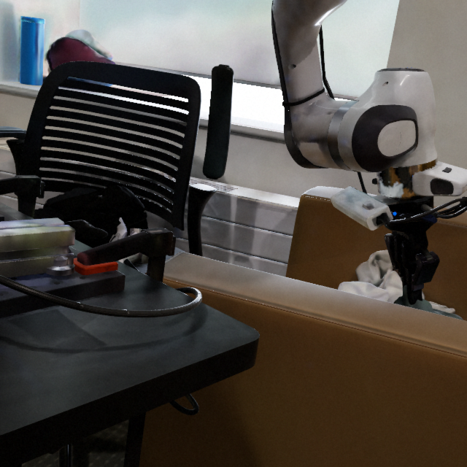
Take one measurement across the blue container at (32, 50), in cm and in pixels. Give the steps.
Real span ≈ 7.4 cm
Edge pixels: (20, 50), (43, 50)
Apparent span = 43 − 20 = 23 px
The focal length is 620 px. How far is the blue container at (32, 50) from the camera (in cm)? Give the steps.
Depth = focal length × real span / apparent span = 620 × 7.4 / 23 = 199.5 cm
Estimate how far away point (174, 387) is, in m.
0.444
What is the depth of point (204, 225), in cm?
166.9
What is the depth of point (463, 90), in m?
1.443
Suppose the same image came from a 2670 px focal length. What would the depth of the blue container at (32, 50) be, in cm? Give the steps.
Depth = focal length × real span / apparent span = 2670 × 7.4 / 23 = 859.0 cm
